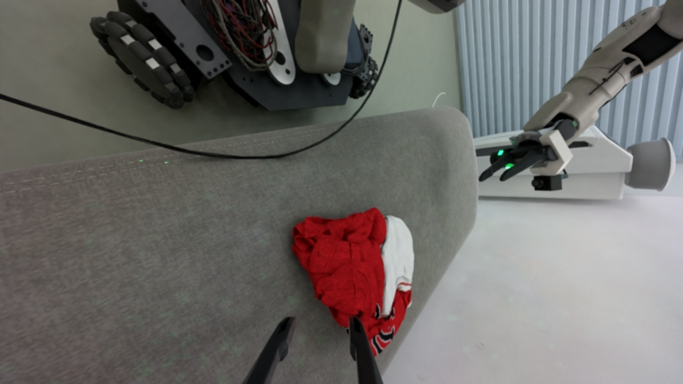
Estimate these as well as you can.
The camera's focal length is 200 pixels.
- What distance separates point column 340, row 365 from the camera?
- 27.1 cm
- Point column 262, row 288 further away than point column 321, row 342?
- nope
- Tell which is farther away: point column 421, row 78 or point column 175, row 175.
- point column 421, row 78
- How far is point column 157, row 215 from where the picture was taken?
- 16.3 cm
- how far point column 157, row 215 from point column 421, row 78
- 148.6 cm
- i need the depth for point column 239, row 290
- 18.5 cm
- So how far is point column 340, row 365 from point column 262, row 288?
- 17.4 cm
